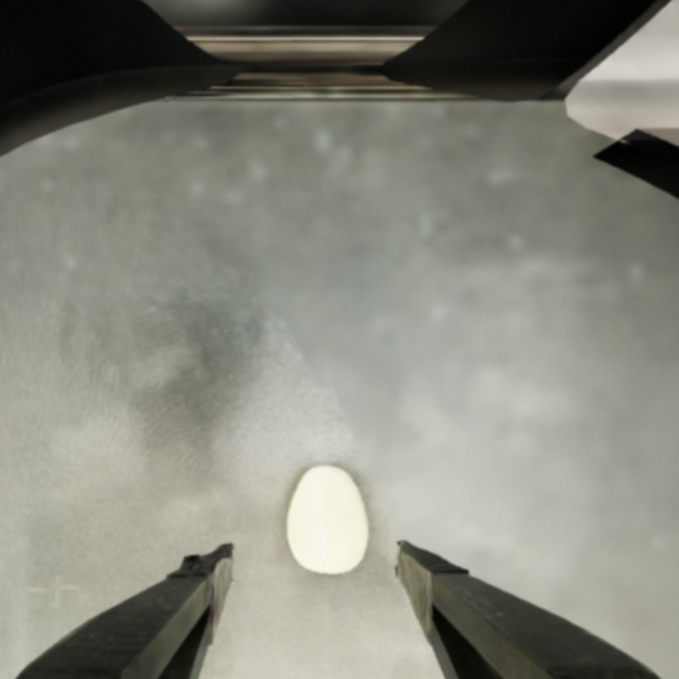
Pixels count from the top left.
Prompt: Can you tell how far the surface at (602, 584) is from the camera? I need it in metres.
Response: 0.178

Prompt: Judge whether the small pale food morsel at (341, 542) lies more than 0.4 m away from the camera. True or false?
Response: false

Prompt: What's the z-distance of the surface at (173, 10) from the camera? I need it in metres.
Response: 0.159

